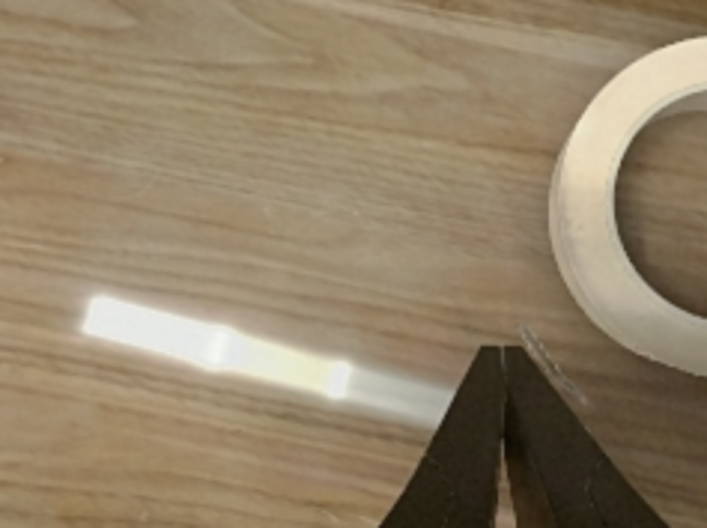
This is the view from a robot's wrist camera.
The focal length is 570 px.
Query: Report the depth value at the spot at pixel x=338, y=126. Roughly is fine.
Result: 22 centimeters.
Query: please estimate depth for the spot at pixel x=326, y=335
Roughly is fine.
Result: 22 centimeters.
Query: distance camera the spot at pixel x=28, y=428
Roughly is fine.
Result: 24 centimeters.
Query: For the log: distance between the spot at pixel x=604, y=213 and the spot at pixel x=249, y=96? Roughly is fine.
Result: 14 centimeters.
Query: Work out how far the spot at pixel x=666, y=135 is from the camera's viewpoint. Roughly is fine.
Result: 20 centimeters.
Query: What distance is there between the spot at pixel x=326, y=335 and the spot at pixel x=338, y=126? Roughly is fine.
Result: 8 centimeters.
